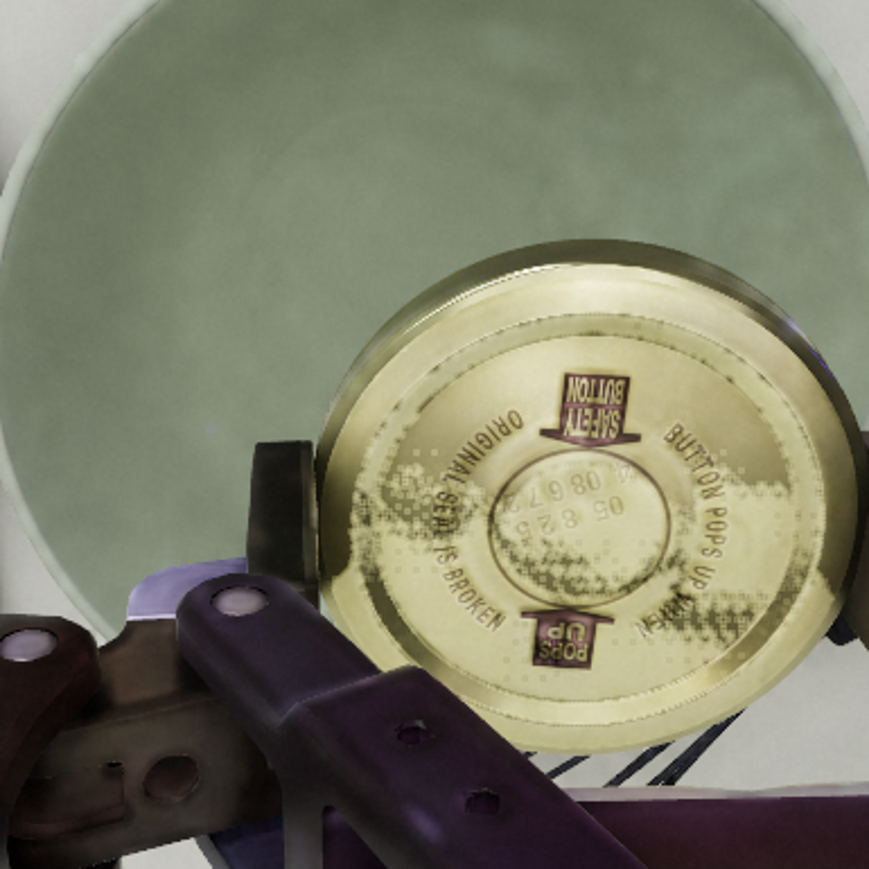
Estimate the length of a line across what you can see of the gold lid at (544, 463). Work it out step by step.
True size ≈ 6.6 cm
Endpoints: (356, 355), (828, 627)
Apparent size = √((828 − 356)² + (627 − 355)²) = 545 px
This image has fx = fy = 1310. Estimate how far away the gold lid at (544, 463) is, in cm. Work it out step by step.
Depth = focal length × true size / apparent size = 1310 × 6.6 / 545 = 15.9 cm
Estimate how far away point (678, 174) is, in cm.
25.1
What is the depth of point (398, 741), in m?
0.092
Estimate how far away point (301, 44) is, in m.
0.245
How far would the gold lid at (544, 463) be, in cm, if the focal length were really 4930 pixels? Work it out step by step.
Depth = focal length × true size / apparent size = 4930 × 6.6 / 545 = 59.7 cm
